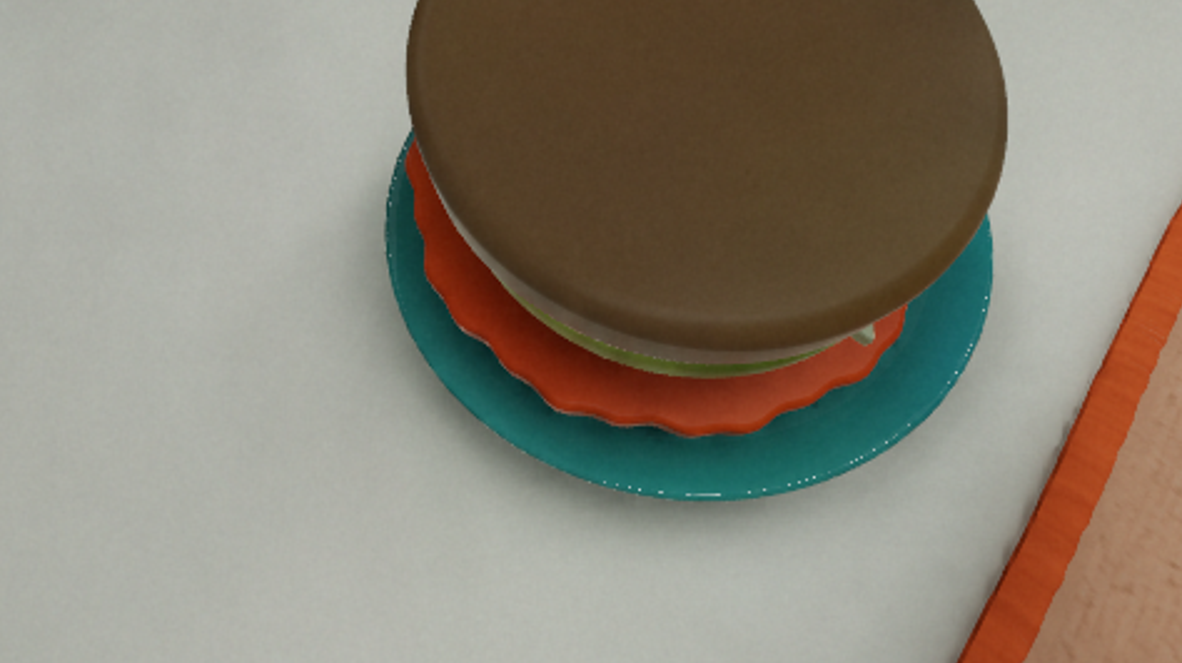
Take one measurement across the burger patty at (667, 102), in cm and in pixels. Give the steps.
Physical span ≈ 6.4 cm
Endpoints: (408, 102), (1006, 102)
Apparent span = 1006 − 408 = 598 px
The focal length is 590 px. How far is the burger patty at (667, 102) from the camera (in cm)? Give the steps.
Distance = focal length × physical span ÷ apparent span = 590 × 6.4 ÷ 598 = 6.3 cm
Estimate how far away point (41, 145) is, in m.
0.12
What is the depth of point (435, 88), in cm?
6.1
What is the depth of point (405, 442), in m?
0.09
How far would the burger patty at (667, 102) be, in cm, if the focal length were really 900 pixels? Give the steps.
Distance = focal length × physical span ÷ apparent span = 900 × 6.4 ÷ 598 = 9.6 cm
